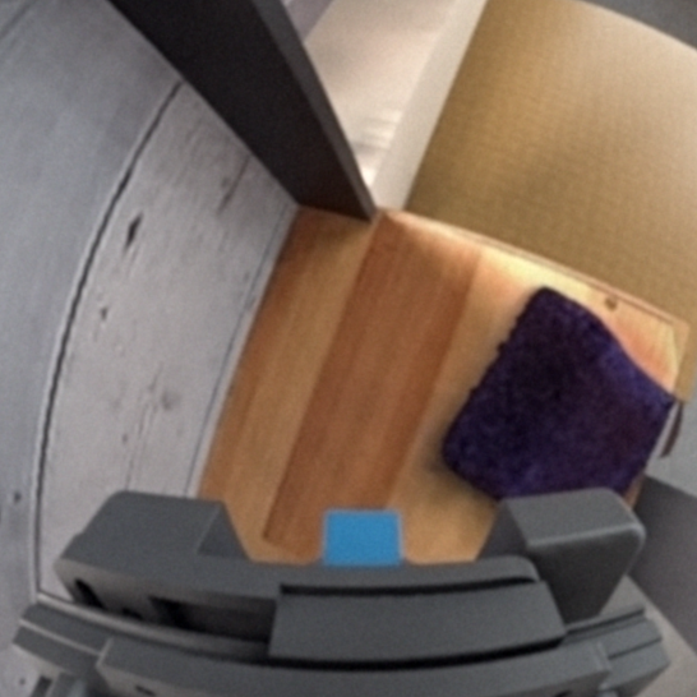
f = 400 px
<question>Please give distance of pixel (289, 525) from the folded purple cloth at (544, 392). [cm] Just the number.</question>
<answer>15.8</answer>
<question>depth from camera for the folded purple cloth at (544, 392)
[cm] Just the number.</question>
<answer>17.5</answer>
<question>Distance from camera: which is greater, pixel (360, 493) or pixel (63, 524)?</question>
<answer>pixel (360, 493)</answer>
